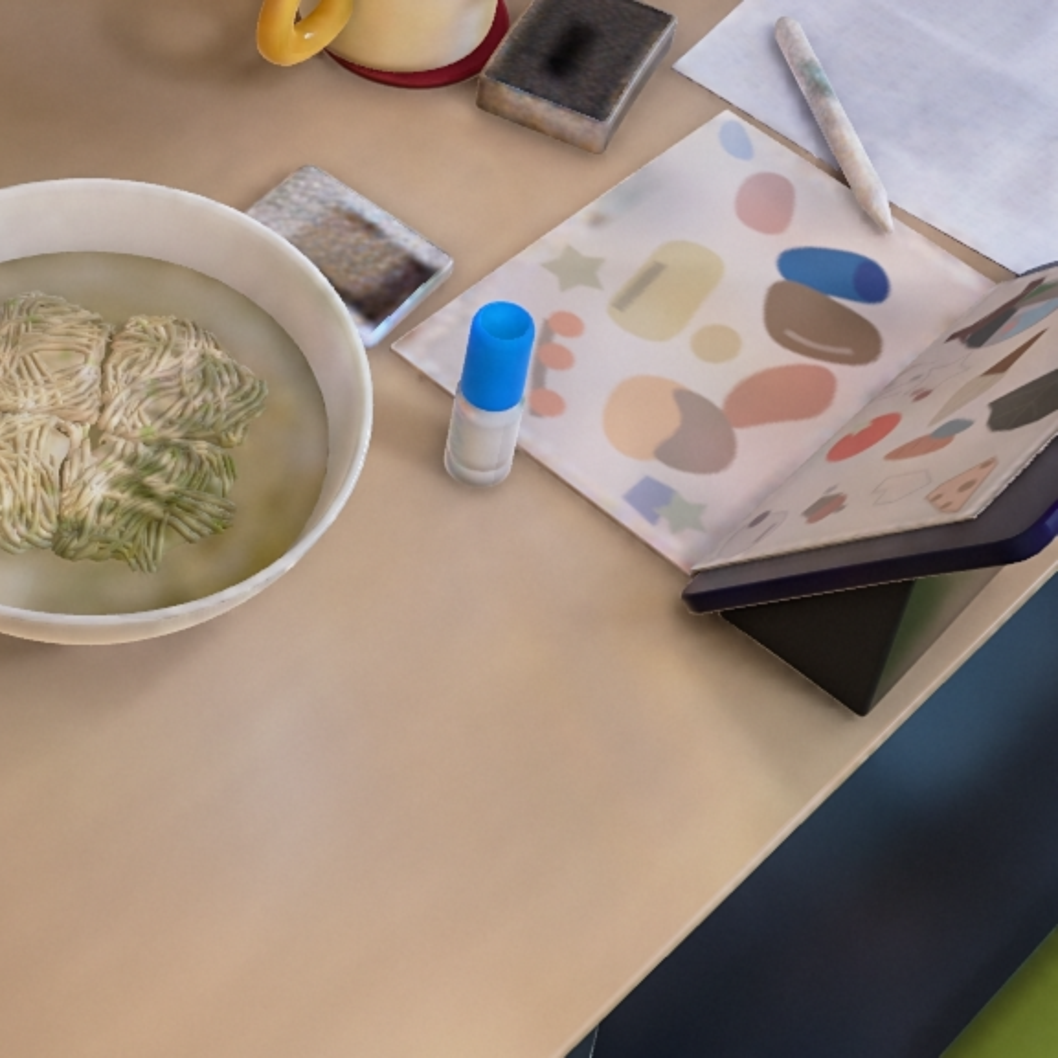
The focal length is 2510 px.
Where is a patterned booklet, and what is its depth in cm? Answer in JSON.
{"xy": [667, 344], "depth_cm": 104.9}
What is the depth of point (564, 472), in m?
1.00
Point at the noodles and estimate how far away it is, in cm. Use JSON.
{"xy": [21, 368], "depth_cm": 90.9}
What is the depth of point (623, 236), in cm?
108.6
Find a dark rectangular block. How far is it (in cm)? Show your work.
Position in the image: (548, 89)
Edges: (505, 33), (643, 88)
Apparent size = √((643 − 505)² + (88 − 33)²) = 149 px
True size ≈ 6.8 cm
Depth = focal length × true size / apparent size = 2510 × 6.8 / 149 = 114.6 cm
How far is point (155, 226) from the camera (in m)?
0.95
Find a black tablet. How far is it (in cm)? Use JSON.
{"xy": [803, 601], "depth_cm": 92.6}
